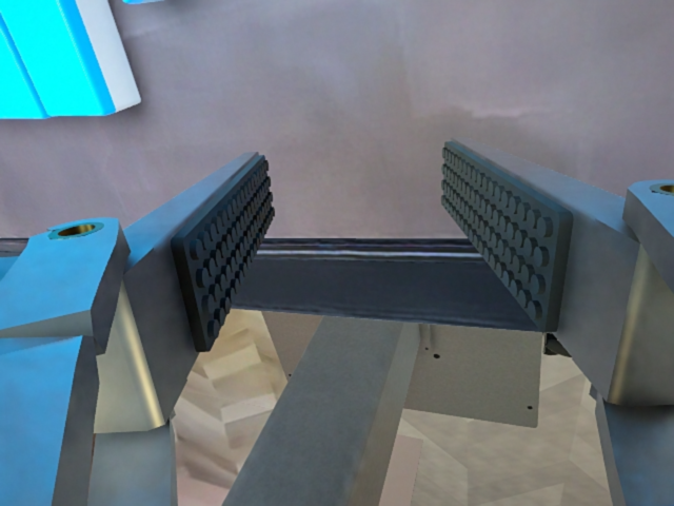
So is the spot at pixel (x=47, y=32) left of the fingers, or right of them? Left.
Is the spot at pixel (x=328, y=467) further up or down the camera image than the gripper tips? Down.
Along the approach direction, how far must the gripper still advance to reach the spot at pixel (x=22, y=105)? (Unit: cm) 8.1 cm.
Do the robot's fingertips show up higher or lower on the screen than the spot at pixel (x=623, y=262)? Higher.
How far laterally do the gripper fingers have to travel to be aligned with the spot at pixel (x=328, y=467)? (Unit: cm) 1.8 cm to the left.
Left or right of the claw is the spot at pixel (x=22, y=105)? Left.
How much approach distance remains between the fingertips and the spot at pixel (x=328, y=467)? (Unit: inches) 8.6 in.
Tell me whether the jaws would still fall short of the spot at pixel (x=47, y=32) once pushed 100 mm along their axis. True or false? False.
